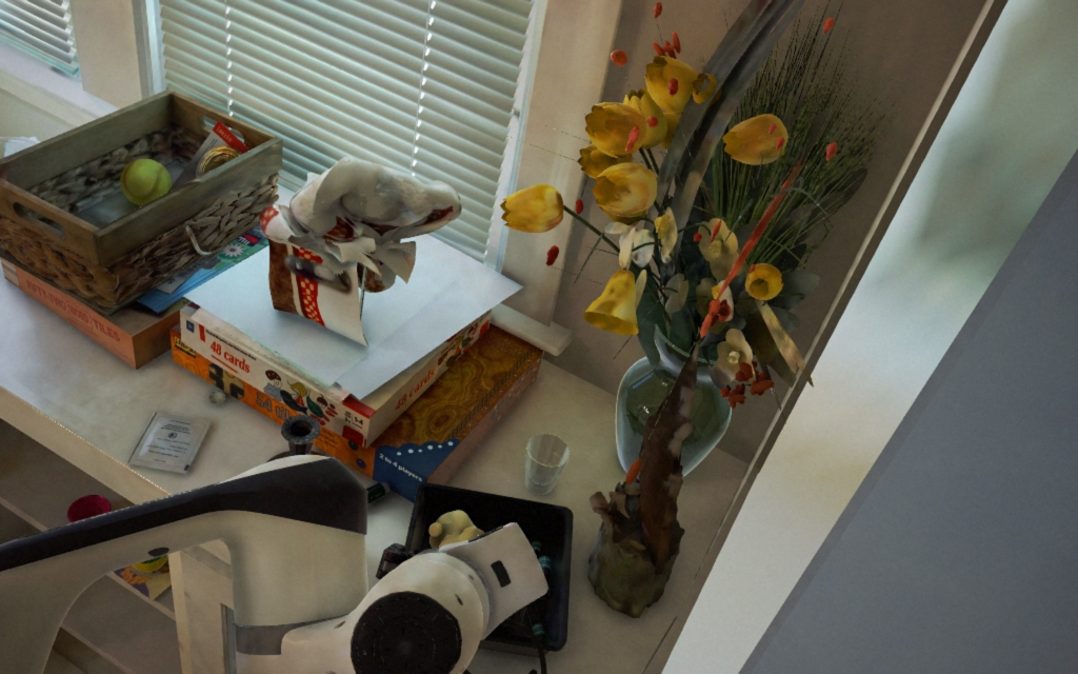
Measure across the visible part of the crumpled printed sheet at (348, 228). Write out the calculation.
Real size ~ 19.7 cm
Opposite edges: (292, 312), (390, 168)
Size in the image = sqrt((390 - 292)**2 + (312 - 168)**2) = 174 px
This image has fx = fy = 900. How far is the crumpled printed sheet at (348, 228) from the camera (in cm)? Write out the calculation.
Depth = focal length * real size / size in the image = 900 * 19.7 / 174 = 101.9 cm
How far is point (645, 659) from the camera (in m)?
0.93
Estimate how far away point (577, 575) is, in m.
0.99
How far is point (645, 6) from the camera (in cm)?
92.4
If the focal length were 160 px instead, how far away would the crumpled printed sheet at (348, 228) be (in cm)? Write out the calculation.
Depth = focal length * real size / size in the image = 160 * 19.7 / 174 = 18.1 cm
